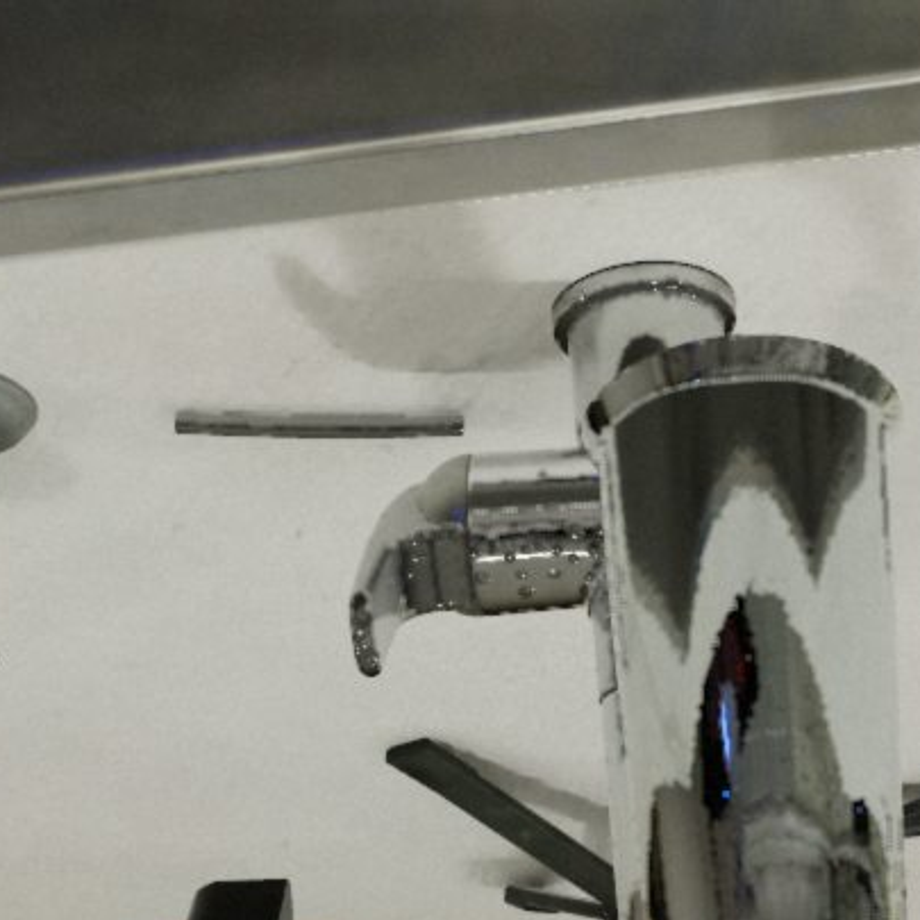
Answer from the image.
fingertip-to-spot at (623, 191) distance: 343 mm
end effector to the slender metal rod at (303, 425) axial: 426 mm
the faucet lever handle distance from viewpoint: 501 mm
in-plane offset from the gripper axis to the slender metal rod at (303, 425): 74 mm to the left, 40 mm down
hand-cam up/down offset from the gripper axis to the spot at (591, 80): 62 mm up
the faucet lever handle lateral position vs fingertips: 34 mm to the left
